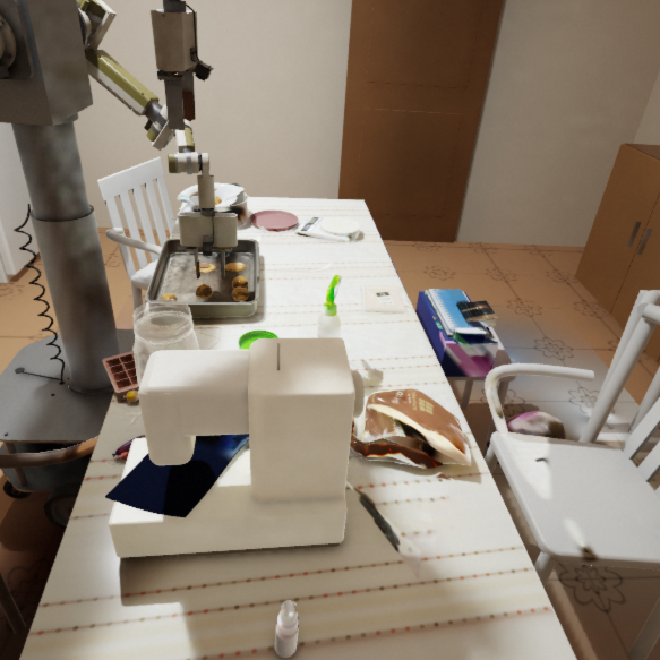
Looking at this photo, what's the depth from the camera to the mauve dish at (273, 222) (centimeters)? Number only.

194.4

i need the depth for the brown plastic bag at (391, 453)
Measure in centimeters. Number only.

97.6

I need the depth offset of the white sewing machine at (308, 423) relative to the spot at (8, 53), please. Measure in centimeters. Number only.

-32.5

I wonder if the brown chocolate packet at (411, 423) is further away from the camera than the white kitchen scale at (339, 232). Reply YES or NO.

NO

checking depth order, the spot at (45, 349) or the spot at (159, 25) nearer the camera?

spot at (159, 25)

